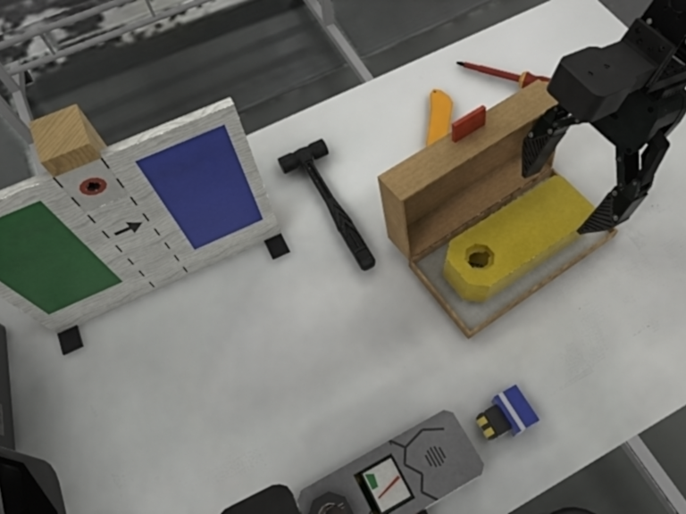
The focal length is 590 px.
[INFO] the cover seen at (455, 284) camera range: 69 centimeters
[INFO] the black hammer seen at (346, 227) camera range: 75 centimeters
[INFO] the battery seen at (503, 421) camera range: 62 centimeters
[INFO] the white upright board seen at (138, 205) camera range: 61 centimeters
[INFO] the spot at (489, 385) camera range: 66 centimeters
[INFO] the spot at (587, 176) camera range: 77 centimeters
